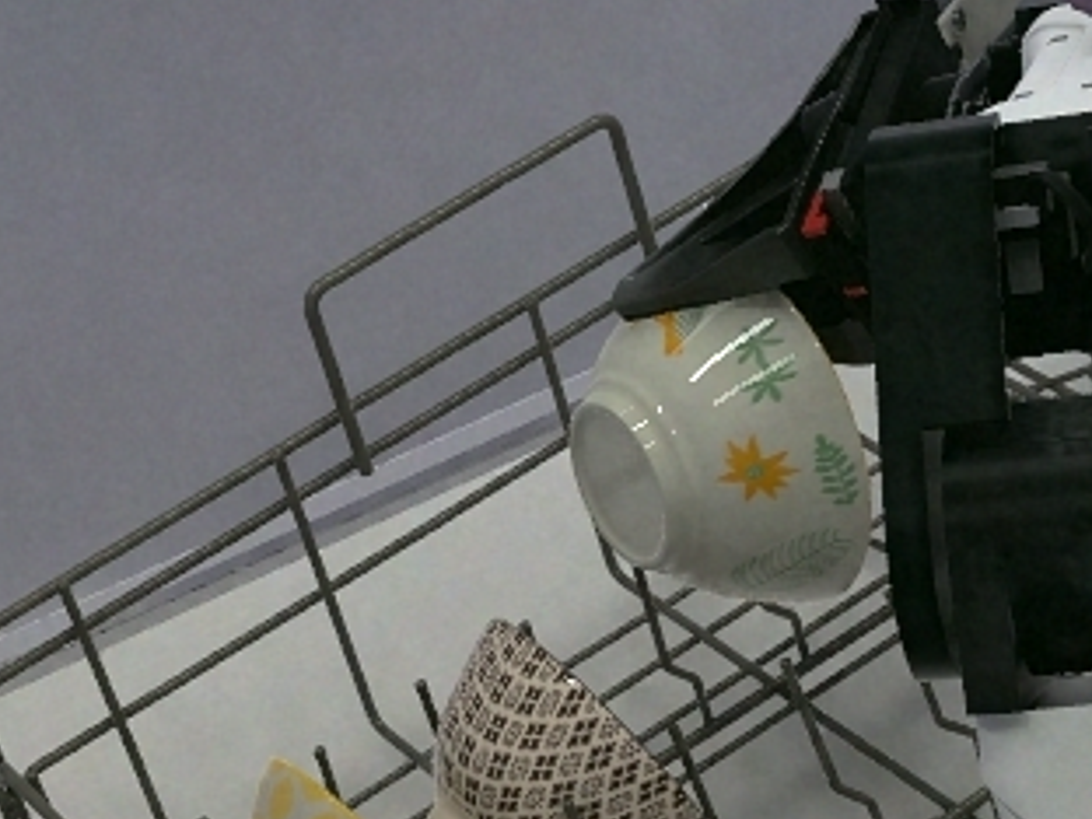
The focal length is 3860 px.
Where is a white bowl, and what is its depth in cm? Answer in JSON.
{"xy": [740, 428], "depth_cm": 118.7}
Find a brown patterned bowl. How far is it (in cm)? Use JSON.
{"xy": [505, 778], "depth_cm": 121.4}
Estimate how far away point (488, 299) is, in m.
1.558
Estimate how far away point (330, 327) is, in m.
1.538
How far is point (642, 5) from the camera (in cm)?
151.2
